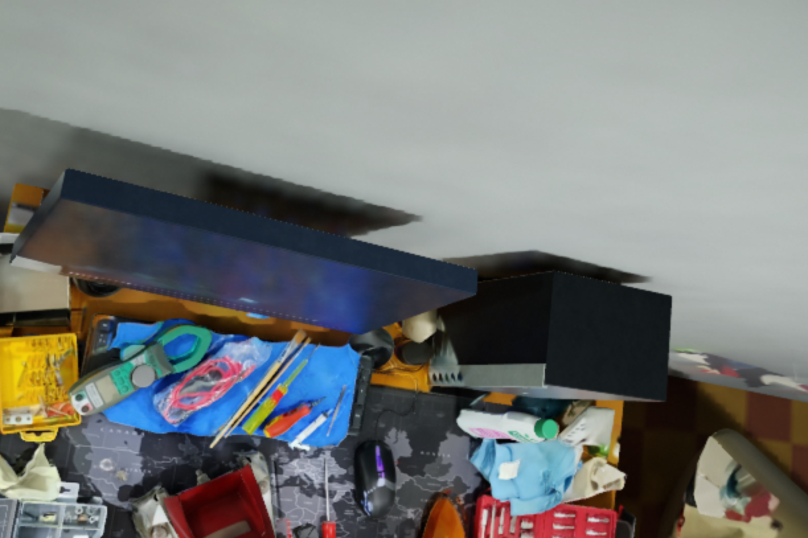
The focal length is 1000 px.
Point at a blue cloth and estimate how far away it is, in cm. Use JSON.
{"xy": [325, 360], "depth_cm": 157.7}
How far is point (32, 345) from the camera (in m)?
1.39
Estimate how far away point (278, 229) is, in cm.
116.8
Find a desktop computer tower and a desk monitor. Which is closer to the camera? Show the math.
Desktop computer tower: pixel (553, 312), depth ≈ 144.9 cm
Desk monitor: pixel (300, 275), depth ≈ 126.3 cm
Depths: 126.3 < 144.9
Answer: desk monitor
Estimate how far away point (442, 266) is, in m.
1.28
